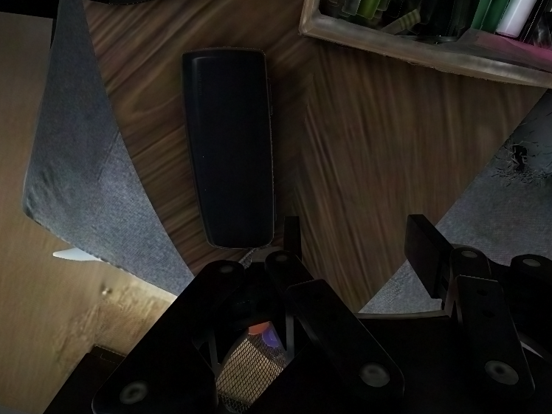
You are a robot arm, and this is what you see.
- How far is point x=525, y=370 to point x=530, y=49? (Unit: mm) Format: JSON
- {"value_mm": 200}
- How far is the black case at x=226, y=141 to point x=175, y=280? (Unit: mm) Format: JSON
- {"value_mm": 762}
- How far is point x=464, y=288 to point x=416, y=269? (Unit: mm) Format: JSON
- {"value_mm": 58}
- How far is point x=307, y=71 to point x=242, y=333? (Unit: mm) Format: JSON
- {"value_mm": 210}
